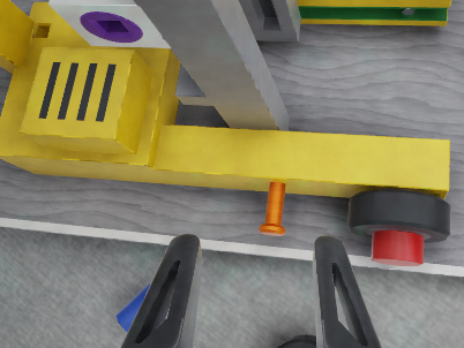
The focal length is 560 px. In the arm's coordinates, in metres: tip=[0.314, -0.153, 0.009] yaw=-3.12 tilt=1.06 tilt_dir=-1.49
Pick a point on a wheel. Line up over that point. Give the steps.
Wheel: at (402, 221)
Spot straight below the gripper: (296, 277)
Error right in the picture ~ 0.032 m
Error up in the picture ~ 0.010 m
Picture right, in the arm's axes = (cos(yaw), sin(yaw)) = (cos(-3.12), sin(-3.12)) = (-1.000, -0.022)
Picture up, in the arm's axes = (-sin(yaw), cos(yaw)) = (0.022, -1.000)
Move = error right * picture right + error up * picture up = 0.032 * (-1.000, -0.022) + 0.010 * (0.022, -1.000) = (-0.032, -0.011) m
Target = tip + move = (0.314, -0.153) + (-0.032, -0.011) = (0.282, -0.164) m
Length of the move = sqrt((-0.032)**2 + (-0.011)**2) = 0.034 m
Lined up before moving (within 0.02 m)? 0.034 >= 0.02, so no
